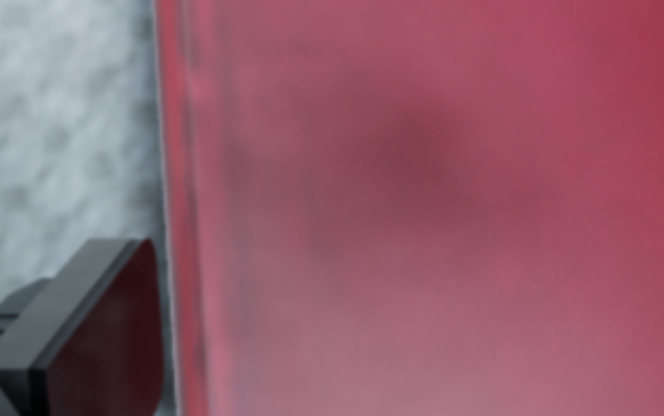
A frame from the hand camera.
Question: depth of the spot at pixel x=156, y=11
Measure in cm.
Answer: about 17.1 centimeters

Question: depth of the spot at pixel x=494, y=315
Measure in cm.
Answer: about 19.9 centimeters

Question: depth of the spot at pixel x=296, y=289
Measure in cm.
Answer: about 18.1 centimeters

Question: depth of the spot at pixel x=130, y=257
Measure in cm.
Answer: about 13.2 centimeters

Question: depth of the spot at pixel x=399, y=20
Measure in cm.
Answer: about 18.3 centimeters

